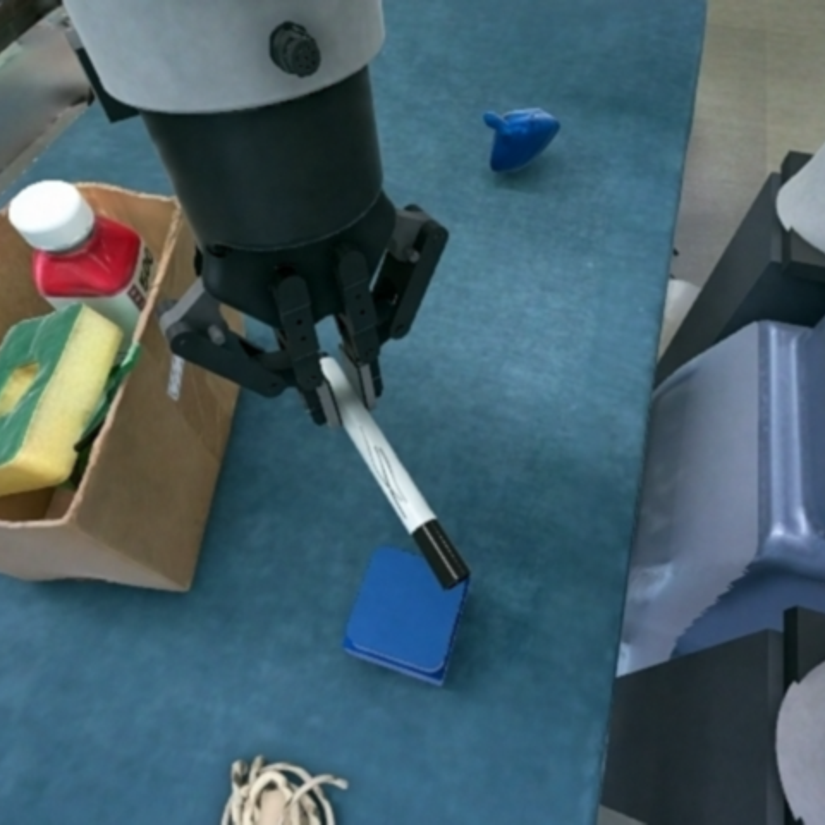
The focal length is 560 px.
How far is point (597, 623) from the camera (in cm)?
39.1
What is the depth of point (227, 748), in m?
0.357
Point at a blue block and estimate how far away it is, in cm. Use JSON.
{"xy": [404, 633], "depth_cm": 33.2}
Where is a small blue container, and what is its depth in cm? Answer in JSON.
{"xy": [519, 145], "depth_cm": 56.3}
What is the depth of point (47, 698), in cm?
37.3
